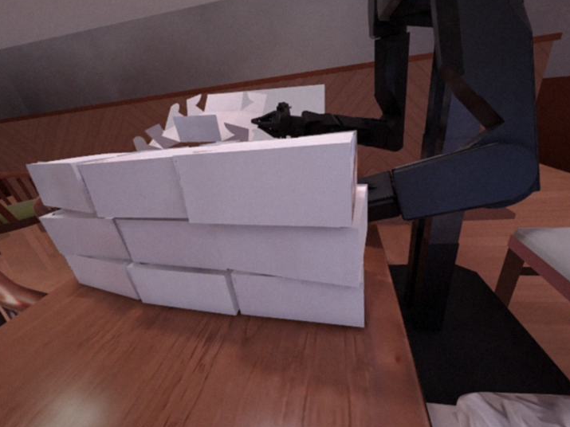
Input: Tell me which of pixel (454,60) and the white box at (293,197) is more distant from the lens. Tell me briefly.
Output: Pixel (454,60) is further away.
Input: Could you work out the distance between the white box at (293,197) and pixel (559,389), in cm? Tell me briefly.
Output: Looks like 94.9 cm.
Input: What depth would a depth sensor at the camera report for pixel (96,165), in cm? Tell me briefly.
Output: 28.7 cm from the camera.
Input: depth of pixel (559,389)
Measure in cm. Tell me briefly.
Output: Depth: 61.7 cm.
